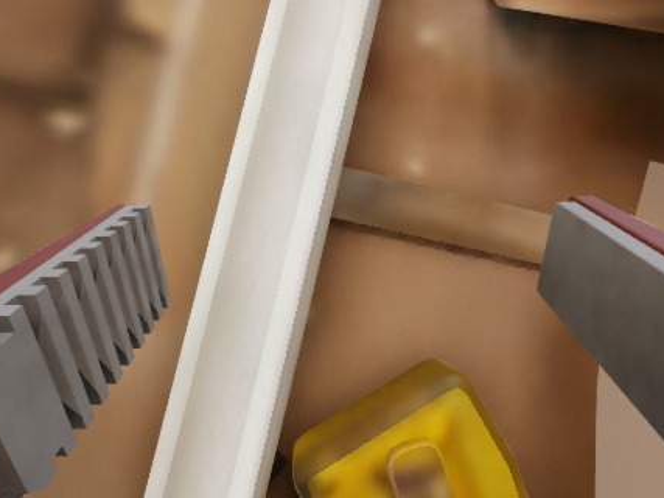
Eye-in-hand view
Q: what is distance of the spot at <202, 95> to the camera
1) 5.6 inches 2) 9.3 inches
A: 1
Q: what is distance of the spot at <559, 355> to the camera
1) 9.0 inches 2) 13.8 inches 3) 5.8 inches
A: 3
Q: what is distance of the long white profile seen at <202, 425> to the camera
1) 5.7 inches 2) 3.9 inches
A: 2
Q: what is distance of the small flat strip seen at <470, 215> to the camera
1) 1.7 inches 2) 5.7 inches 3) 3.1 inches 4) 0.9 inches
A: 2
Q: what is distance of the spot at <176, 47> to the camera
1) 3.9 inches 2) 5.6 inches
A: 2
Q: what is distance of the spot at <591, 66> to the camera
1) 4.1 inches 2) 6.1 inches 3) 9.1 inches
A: 2
